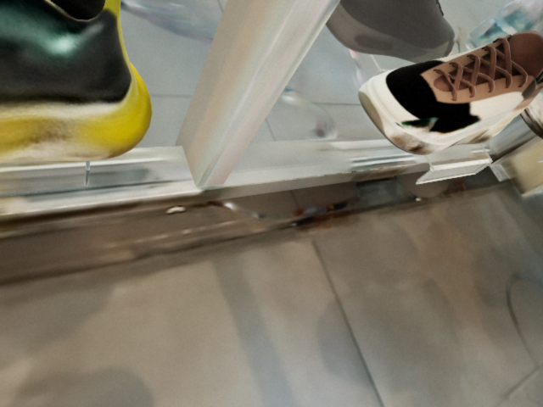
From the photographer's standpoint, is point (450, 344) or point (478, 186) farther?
point (478, 186)

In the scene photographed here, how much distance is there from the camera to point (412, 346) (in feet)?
1.77

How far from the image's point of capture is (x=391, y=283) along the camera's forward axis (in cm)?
58.2

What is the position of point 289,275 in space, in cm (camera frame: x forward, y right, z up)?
(50.6, 2.6, -10.2)

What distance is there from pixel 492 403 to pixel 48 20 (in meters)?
0.71

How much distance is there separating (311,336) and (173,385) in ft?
0.61

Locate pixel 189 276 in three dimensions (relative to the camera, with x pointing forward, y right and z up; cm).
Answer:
(44.2, -10.2, -9.1)

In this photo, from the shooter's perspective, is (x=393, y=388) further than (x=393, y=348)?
No

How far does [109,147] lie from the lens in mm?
213

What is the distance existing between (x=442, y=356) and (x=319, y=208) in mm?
301

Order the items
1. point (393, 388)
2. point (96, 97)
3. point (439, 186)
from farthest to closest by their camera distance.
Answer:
1. point (439, 186)
2. point (393, 388)
3. point (96, 97)

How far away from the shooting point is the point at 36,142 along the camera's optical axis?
0.19 m

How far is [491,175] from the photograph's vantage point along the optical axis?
0.90 meters

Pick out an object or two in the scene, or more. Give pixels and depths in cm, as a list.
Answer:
- shoe (439, 119): 33.9 cm

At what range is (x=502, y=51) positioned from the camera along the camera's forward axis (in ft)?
1.18

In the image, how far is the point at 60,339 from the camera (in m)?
0.36

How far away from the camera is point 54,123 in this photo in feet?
0.60

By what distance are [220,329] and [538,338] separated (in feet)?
2.07
